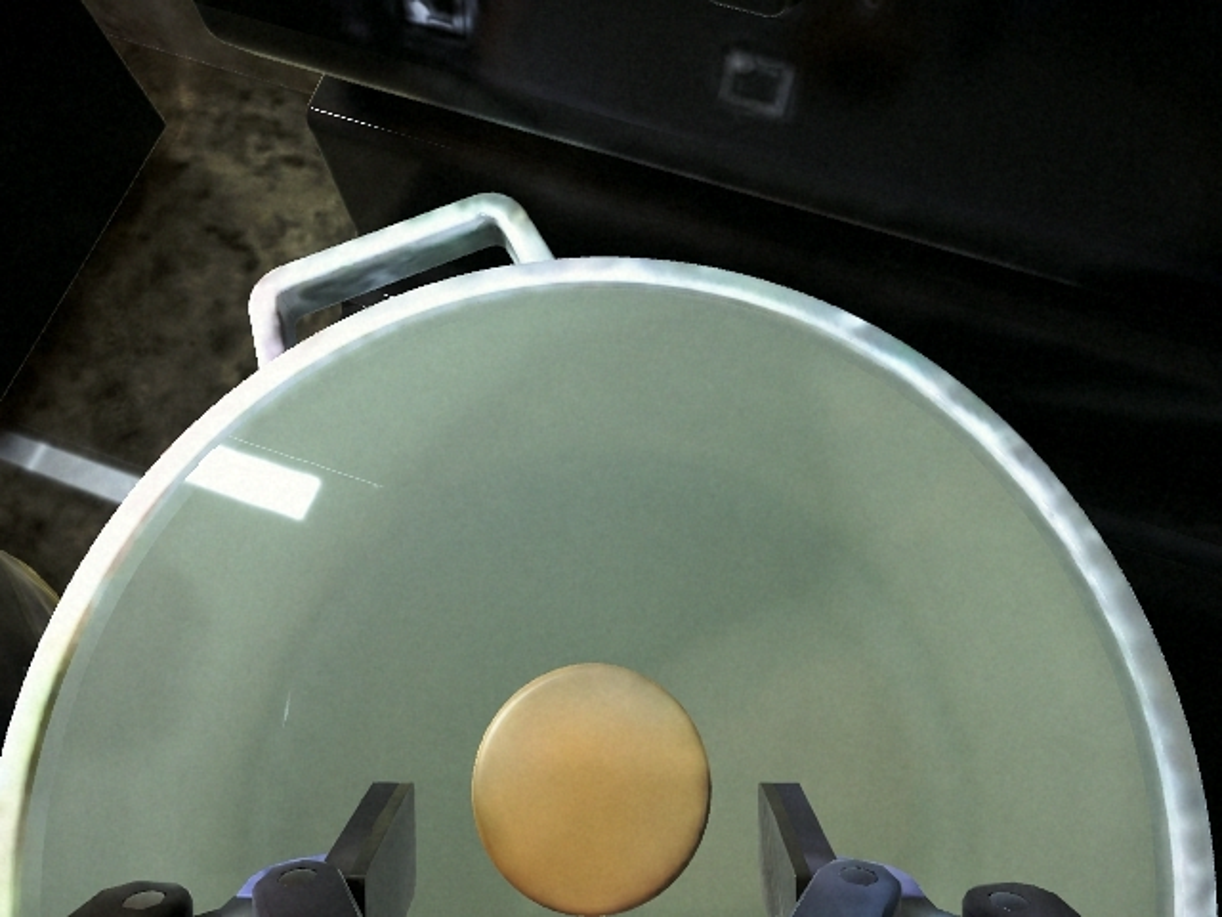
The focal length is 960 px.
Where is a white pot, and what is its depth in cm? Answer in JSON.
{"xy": [442, 234], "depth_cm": 25.6}
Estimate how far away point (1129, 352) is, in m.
0.27
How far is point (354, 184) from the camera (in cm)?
32.8
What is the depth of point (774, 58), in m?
0.20
